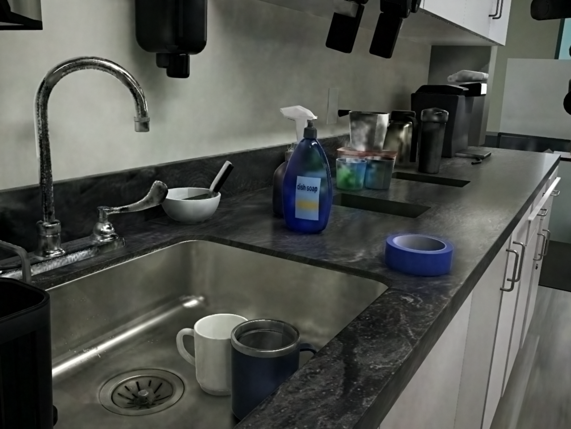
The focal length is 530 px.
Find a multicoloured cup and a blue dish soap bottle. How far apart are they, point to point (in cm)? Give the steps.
Multicoloured cup: at (349, 174), depth ≈ 140.3 cm
Blue dish soap bottle: at (305, 198), depth ≈ 98.9 cm
Difference across the image ≈ 15.3 cm
Depth difference = 140.3 - 98.9 = 41.4 cm
Distance = √(difference across the image² + depth difference²) = √(15.3² + 41.4²) = 44.1 cm
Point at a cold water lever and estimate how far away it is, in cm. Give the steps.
Location: (156, 191)
Opposite edges: (101, 218), (167, 188)
Apparent size = √((167 - 101)² + (218 - 188)²) = 72 px
Actual size ≈ 11.6 cm
Depth = focal length × actual size / apparent size = 530 × 11.6 / 72 = 85.4 cm
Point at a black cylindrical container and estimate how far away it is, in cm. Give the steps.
Location: (433, 125)
Opposite edges: (431, 173), (434, 107)
Apparent size = √((434 - 431)² + (173 - 107)²) = 66 px
Actual size ≈ 21.0 cm
Depth = focal length × actual size / apparent size = 530 × 21.0 / 66 = 168.6 cm
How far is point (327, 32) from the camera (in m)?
1.623
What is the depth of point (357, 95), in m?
1.898
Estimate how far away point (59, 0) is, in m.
0.828
